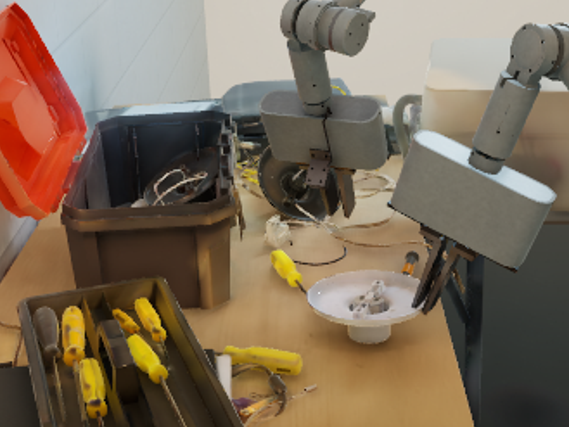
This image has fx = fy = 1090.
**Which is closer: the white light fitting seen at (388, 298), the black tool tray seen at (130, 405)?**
the black tool tray

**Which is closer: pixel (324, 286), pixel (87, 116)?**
pixel (324, 286)

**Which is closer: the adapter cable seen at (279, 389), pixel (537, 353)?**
the adapter cable seen at (279, 389)

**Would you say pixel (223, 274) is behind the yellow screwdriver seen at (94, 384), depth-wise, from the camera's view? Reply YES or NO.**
YES

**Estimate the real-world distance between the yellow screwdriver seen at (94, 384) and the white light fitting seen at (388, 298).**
0.38m

